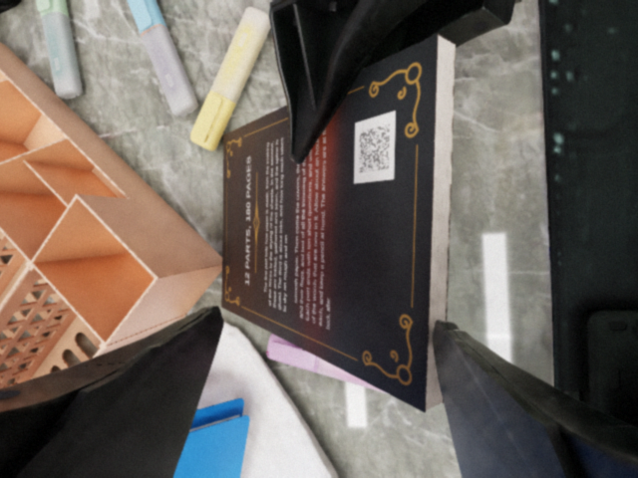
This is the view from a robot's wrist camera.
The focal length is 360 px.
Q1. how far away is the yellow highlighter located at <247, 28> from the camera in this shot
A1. 286 millimetres

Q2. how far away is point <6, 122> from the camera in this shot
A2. 337 millimetres

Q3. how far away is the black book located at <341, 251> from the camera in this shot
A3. 180 millimetres

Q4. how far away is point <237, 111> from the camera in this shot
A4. 308 millimetres

